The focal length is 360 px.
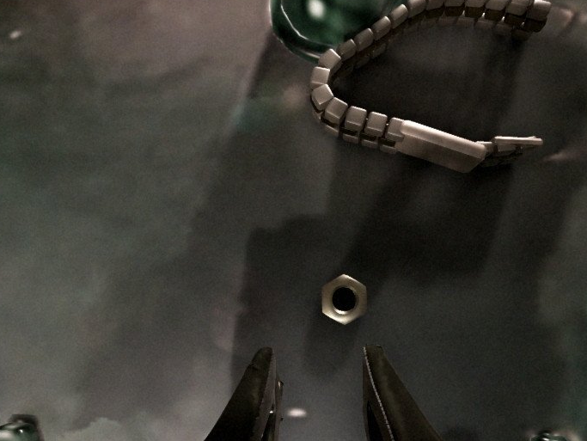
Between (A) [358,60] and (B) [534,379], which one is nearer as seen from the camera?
(B) [534,379]

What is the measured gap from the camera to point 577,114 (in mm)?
135

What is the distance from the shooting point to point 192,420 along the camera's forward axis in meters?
0.122

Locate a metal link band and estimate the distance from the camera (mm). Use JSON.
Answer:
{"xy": [397, 140], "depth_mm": 125}

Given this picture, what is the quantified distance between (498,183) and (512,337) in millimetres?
55

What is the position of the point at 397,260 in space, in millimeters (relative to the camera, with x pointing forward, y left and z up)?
(129, -38, -15)

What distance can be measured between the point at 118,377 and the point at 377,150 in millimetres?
127

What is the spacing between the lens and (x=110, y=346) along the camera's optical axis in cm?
13.0

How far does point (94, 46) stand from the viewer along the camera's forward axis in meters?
0.156

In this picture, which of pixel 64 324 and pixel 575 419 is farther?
pixel 64 324

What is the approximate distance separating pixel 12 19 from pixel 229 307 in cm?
14.8

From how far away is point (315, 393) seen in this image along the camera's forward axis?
121mm

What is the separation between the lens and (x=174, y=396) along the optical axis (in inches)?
4.90

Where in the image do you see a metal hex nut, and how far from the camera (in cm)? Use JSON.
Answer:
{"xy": [331, 289], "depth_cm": 12.1}

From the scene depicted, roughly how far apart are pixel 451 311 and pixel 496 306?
0.62 inches

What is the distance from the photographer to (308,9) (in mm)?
133

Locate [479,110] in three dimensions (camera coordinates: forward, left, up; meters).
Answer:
(0.138, -0.070, 0.040)

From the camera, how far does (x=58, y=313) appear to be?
0.134 meters
